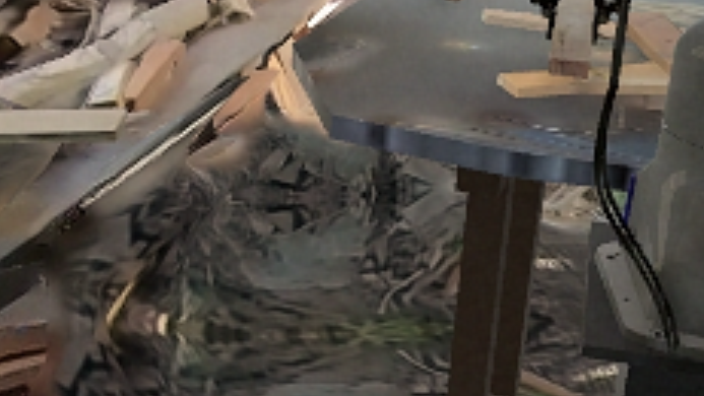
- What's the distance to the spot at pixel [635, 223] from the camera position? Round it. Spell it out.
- one hundred twenty-nine centimetres
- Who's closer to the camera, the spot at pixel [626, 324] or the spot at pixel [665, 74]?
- the spot at pixel [626, 324]
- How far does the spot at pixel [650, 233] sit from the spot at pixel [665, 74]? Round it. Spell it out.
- fifty-eight centimetres
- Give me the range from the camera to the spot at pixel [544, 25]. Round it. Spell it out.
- one hundred ninety-two centimetres
